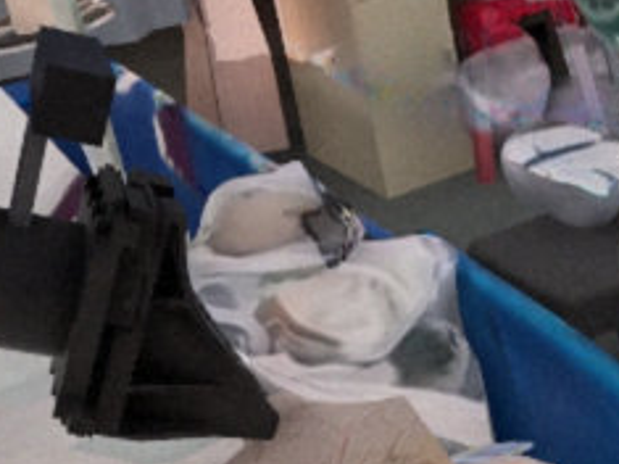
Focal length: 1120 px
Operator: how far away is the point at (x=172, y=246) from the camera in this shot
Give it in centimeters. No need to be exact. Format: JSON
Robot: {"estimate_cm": 44}
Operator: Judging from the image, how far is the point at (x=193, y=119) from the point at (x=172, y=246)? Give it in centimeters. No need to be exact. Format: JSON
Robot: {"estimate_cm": 99}
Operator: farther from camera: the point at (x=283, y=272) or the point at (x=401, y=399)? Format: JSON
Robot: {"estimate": "point at (x=283, y=272)"}
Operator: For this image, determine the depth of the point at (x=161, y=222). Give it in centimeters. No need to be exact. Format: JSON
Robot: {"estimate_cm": 42}
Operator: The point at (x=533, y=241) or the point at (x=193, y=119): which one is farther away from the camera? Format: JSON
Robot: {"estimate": "point at (x=533, y=241)"}
